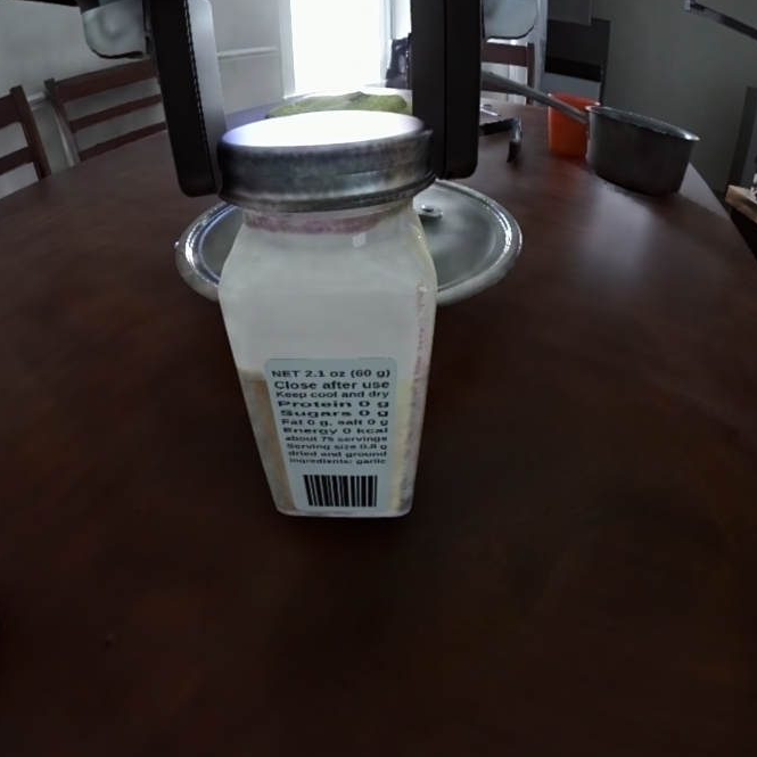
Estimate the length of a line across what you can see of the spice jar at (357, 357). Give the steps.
Actual size ≈ 4.0 cm
Opposite edges: (236, 367), (431, 352)
Size in the image = √((431 − 236)² + (367 − 352)²) = 196 px
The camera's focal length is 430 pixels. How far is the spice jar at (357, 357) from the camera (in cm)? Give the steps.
Depth = focal length × actual size / size in the image = 430 × 4.0 / 196 = 8.8 cm
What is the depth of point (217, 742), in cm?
7.2
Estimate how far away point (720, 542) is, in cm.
10.1
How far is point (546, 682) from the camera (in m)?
0.081
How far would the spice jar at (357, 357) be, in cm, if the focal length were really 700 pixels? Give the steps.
Depth = focal length × actual size / size in the image = 700 × 4.0 / 196 = 14.3 cm
